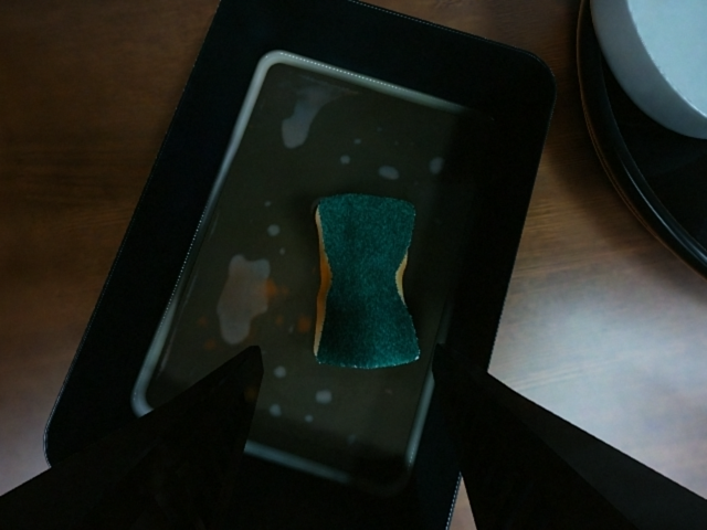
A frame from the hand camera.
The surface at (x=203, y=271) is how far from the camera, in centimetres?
14.6 cm or so.
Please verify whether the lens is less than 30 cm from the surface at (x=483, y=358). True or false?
true
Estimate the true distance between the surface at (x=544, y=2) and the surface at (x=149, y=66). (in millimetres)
Approximately 298 mm.
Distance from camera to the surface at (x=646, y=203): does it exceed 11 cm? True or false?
true
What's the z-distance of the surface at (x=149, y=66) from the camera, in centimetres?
Roughly 16.7 cm from the viewpoint.
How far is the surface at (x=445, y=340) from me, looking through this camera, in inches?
Its depth is about 5.6 in.
